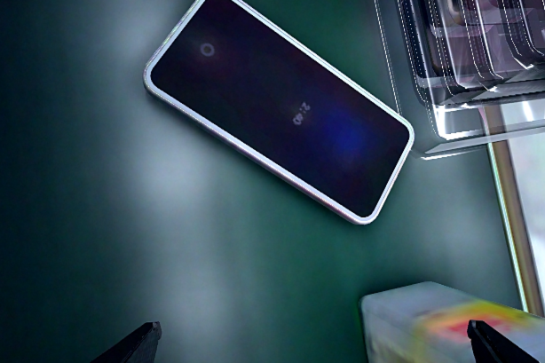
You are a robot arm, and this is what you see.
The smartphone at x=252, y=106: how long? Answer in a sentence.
The estimated length of the smartphone at x=252, y=106 is 0.157 m.

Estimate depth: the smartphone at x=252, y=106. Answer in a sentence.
The range from the camera to the smartphone at x=252, y=106 is 0.219 m.

